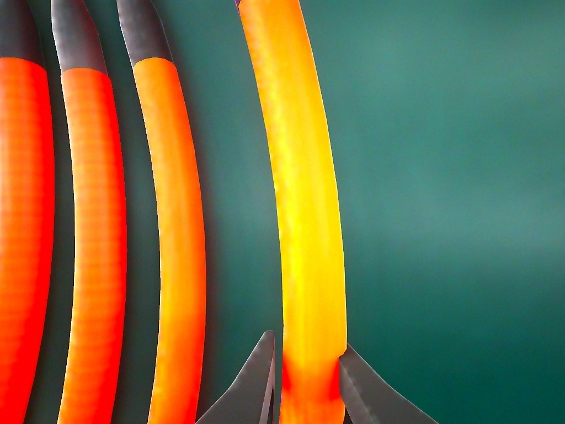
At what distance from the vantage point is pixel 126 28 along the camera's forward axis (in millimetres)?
124

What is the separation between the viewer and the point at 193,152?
0.416 ft

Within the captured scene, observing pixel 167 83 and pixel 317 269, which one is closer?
pixel 317 269

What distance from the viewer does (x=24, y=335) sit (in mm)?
117

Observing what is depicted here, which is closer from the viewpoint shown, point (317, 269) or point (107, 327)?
point (317, 269)

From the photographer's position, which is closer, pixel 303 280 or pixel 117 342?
pixel 303 280

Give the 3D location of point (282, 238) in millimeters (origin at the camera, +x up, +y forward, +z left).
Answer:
(-7, 78, 0)

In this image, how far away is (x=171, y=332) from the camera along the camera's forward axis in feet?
0.369

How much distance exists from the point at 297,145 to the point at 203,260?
0.072 meters

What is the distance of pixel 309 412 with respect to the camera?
7.2 cm

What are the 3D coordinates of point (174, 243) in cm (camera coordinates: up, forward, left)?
(-1.3, 11.5, 4.3)

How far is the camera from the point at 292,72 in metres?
0.075

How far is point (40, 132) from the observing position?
0.412ft

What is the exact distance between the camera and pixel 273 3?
76 mm

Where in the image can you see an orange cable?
(291, 132)

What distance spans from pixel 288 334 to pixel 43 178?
12.5 centimetres

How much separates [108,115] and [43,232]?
0.057 meters
